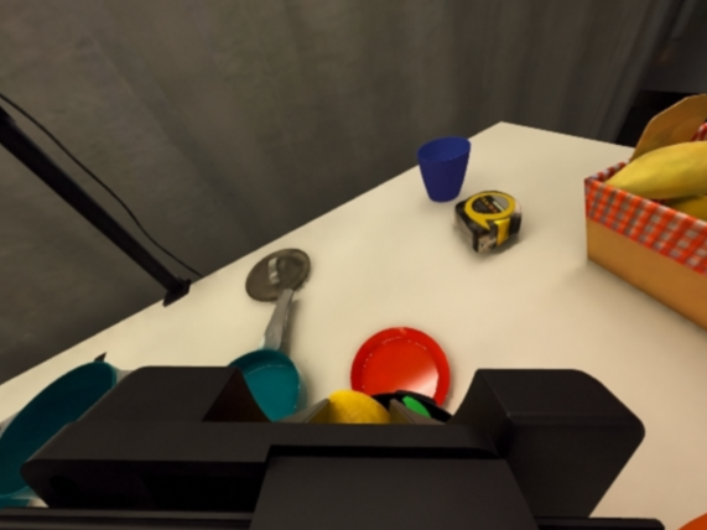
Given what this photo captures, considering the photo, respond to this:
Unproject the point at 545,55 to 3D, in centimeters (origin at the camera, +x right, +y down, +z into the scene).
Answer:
(65.3, -70.6, 92.5)

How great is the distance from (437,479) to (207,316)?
0.444 metres

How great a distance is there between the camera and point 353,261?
0.400 m

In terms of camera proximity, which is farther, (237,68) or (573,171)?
(237,68)

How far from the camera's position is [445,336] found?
27.8cm

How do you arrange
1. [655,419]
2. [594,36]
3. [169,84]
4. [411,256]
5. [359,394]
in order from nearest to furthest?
[359,394] → [655,419] → [411,256] → [169,84] → [594,36]

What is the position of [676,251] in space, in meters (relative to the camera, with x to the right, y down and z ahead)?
(0.258, -0.009, 0.208)

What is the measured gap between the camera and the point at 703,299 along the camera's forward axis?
0.207m

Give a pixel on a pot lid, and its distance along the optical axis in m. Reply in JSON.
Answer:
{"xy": [265, 280], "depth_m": 0.408}

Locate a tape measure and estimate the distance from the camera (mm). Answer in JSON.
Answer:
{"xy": [488, 208], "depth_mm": 335}

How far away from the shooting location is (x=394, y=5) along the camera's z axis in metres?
0.649

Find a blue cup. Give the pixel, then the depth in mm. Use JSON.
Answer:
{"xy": [446, 180], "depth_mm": 402}

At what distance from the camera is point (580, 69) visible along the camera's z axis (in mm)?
1048

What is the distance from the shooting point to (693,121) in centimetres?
23.9

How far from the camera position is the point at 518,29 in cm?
81.9

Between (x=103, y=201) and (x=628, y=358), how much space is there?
0.895 m

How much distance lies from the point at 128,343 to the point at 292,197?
51.8cm

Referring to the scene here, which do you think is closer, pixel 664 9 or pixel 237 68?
pixel 237 68

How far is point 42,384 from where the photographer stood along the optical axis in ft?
1.288

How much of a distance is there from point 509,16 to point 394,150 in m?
0.471
